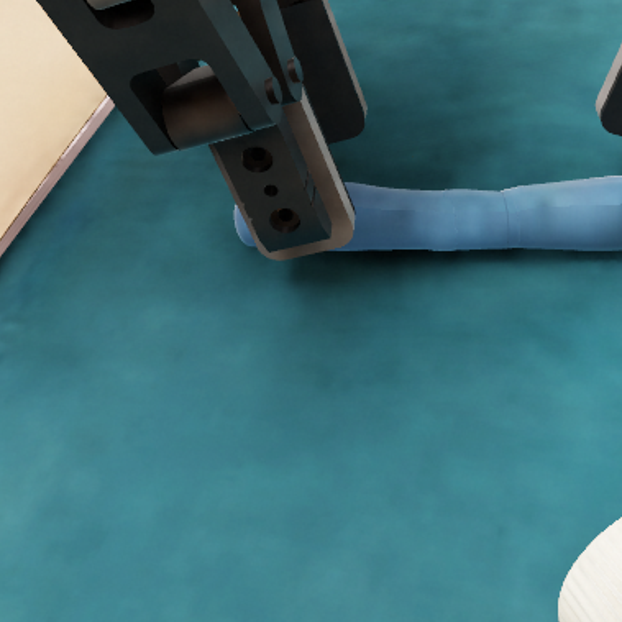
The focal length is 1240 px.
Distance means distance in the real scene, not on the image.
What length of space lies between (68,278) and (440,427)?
9.9cm

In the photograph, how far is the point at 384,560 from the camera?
220 millimetres

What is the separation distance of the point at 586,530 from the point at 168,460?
0.08 metres

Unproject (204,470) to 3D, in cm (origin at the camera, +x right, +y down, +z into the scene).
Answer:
(-2.1, 3.1, 23.9)

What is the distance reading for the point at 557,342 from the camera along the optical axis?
0.26 meters

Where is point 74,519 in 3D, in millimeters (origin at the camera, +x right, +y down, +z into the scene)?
(-44, 39, 232)

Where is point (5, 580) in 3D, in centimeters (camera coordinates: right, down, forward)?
(-5.5, 4.8, 22.2)

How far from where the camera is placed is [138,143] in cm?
33.4

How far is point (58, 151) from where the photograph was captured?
0.33 meters

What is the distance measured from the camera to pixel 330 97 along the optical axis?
11.66 inches

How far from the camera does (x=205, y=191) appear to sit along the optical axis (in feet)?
1.03

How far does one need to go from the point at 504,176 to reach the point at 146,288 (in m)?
0.09

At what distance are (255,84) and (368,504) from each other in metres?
0.08

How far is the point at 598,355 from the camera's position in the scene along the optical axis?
0.26 meters

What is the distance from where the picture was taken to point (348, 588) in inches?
8.49

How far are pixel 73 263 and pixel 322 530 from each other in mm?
104

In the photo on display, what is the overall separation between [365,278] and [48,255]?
7.8 cm

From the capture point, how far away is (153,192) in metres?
0.32
